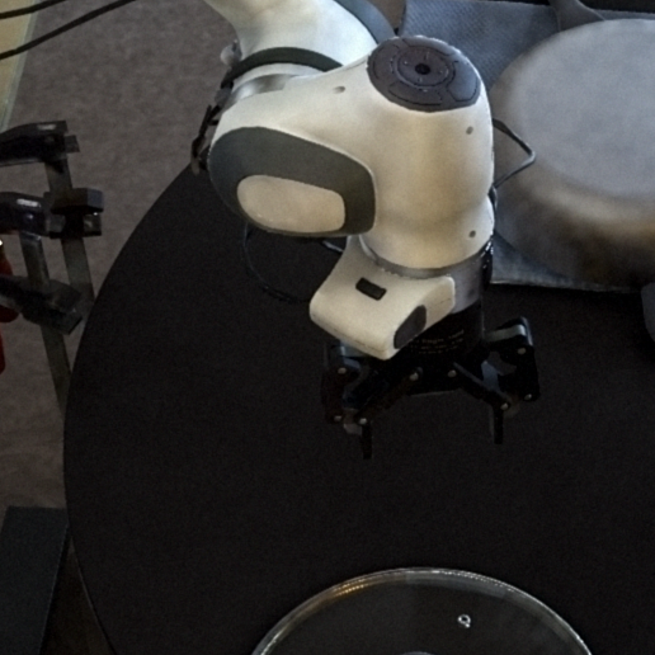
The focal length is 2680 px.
Operator: Tell me the distance between the pan seen at x=597, y=203 and the spot at x=557, y=469. I need it in meters.
Robot: 0.23 metres
Operator: How far do you reckon the spot at x=104, y=62 is from the spot at x=427, y=378 in meters?
Robot: 1.77 metres
Operator: Find the distance between the spot at x=580, y=347 and the camera. I need it in meters.
Robot: 2.15 metres
Operator: Tell me the distance from the viewpoint to the spot at x=499, y=111. I need it in meters.
Robot: 2.22 metres
Operator: Work out which of the pan seen at x=597, y=203 and the spot at x=104, y=62 is closer to the camera.
Robot: the pan seen at x=597, y=203
Operator: How far does the camera sit from the spot at x=76, y=371 in meters?
Robot: 2.16 metres
Operator: Distance of the spot at x=427, y=378 from the lens in meters?
Robot: 1.84 metres
Operator: Give me the depth of the spot at x=524, y=404. I need it in meters.
Robot: 2.11 metres
